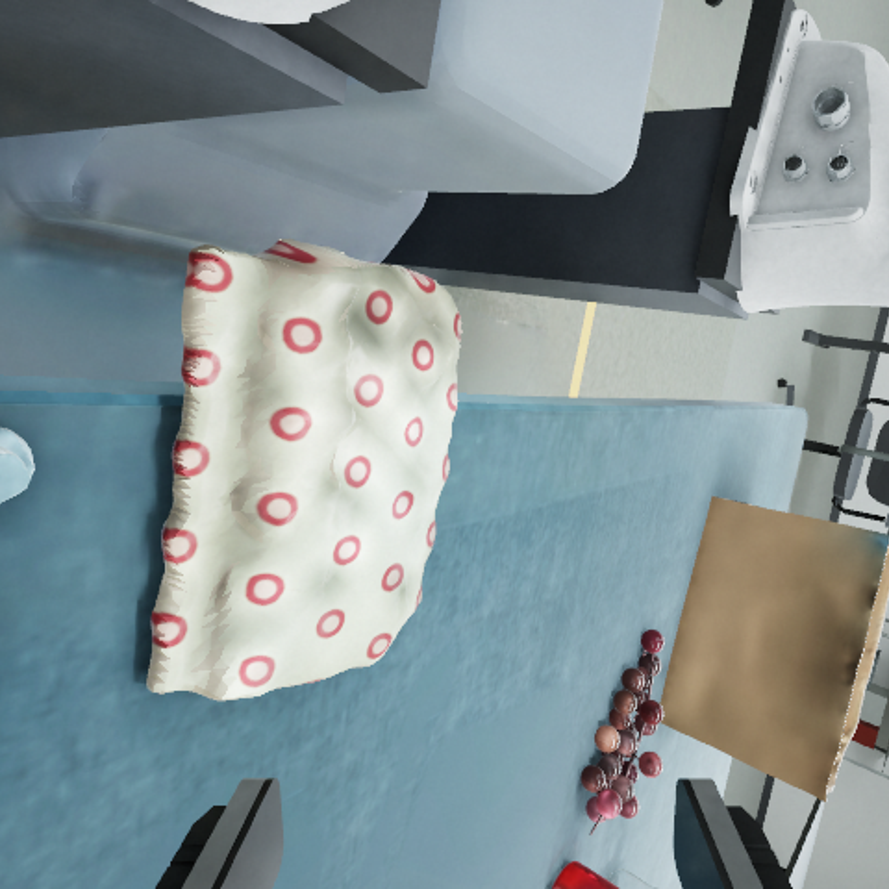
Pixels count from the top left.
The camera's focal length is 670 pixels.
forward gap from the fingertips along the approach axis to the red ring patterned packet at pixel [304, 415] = 2.8 inches
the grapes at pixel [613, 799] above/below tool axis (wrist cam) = Down: 10.6 inches
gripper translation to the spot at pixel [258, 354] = Left: 2.6 inches; up: 3.7 inches; forward: 2.7 inches
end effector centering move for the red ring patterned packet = Left: 2.2 inches; up: 3.0 inches
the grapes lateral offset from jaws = Right: 3.7 inches
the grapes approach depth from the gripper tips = 13.0 inches
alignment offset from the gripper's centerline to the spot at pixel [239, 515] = Left: 3.0 inches; up: 1.8 inches
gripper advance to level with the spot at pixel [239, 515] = 2.6 inches
